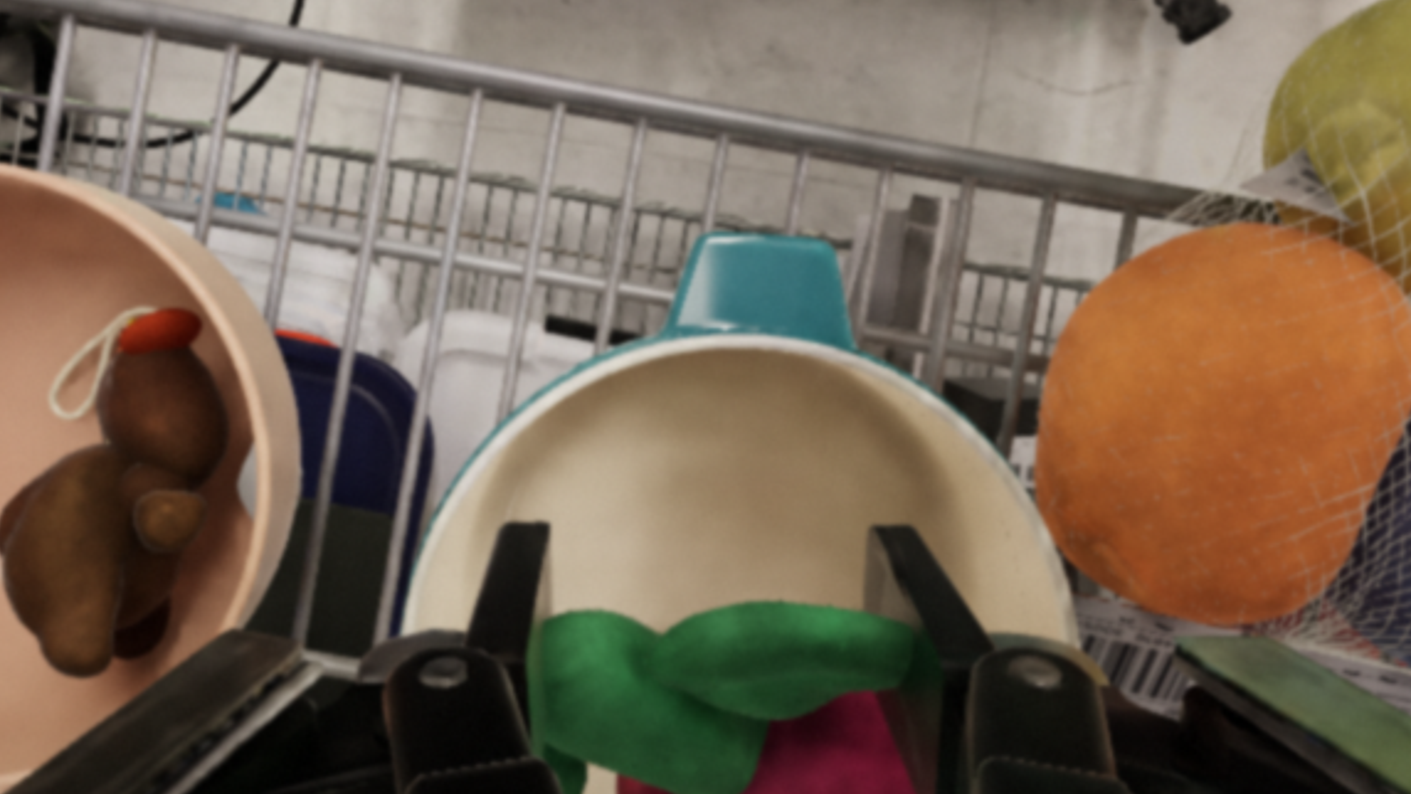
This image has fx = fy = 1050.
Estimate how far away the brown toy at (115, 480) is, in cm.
18.8
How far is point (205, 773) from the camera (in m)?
0.09
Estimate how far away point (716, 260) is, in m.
0.20
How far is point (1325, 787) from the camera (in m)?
0.09
